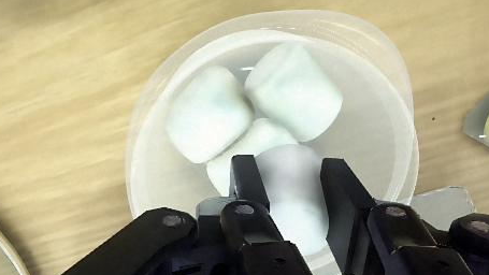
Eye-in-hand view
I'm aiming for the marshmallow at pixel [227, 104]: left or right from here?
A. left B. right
A

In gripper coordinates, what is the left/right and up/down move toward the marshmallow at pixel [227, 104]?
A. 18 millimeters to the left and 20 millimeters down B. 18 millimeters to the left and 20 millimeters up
B

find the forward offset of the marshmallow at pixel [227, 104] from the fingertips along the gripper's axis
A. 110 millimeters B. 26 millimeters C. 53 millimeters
B

